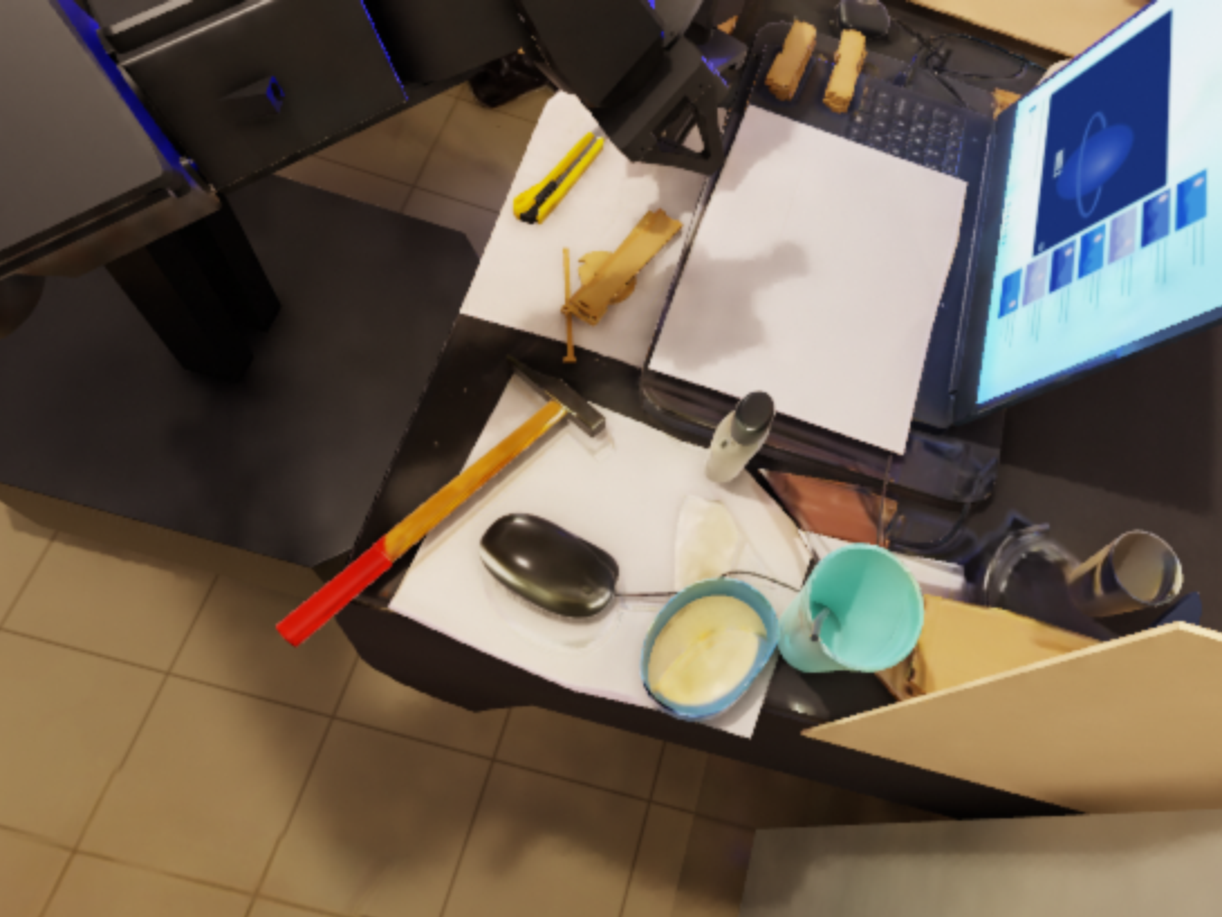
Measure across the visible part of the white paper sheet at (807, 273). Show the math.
Real size ~ 21.5 cm
Edge pixels: (696, 235), (934, 317)
Size in the image = sqrt((934 - 696)**2 + (317 - 235)**2) = 252 px
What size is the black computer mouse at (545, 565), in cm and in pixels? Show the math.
Real size ~ 10.1 cm
Edge pixels: (484, 532), (609, 599)
Size in the image = sqrt((609 - 484)**2 + (599 - 532)**2) = 142 px
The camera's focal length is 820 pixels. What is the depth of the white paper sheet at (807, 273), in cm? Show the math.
Depth = focal length * real size / size in the image = 820 * 21.5 / 252 = 70.0 cm
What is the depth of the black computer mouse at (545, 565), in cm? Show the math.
Depth = focal length * real size / size in the image = 820 * 10.1 / 142 = 58.3 cm
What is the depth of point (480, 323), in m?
0.671
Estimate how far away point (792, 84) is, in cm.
77.1
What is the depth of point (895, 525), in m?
0.668
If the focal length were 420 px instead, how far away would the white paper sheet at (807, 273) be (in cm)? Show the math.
Depth = focal length * real size / size in the image = 420 * 21.5 / 252 = 35.8 cm
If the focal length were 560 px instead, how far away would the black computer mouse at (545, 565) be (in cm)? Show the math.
Depth = focal length * real size / size in the image = 560 * 10.1 / 142 = 39.8 cm
